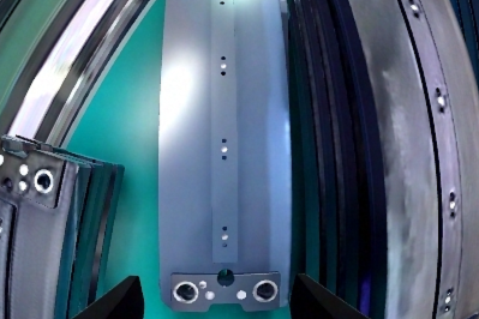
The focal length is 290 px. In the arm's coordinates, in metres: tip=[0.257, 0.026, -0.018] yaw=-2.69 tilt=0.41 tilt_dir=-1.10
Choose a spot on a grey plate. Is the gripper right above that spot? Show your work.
Grey plate: pixel (432, 67)
Spot straight below the gripper: (217, 264)
Gap right in the image ≈ 0.071 m
Gap up in the image ≈ 0.068 m
Image right, in the arm's axes = (cos(yaw), sin(yaw)) = (cos(-2.69), sin(-2.69)) = (-0.900, -0.436)
Image up, in the arm's axes = (-sin(yaw), cos(yaw)) = (0.436, -0.900)
Move = gap right × image right + gap up × image up = 0.071 × (-0.900, -0.436) + 0.068 × (0.436, -0.900) = (-0.034, -0.092) m
Goal = tip + move = (0.257, 0.026) + (-0.034, -0.092) = (0.223, -0.066) m
Distance to move = √((-0.034)² + (-0.092)²) = 0.098 m
Lined up (within 0.02 m)? 0.098 ≥ 0.02, so no
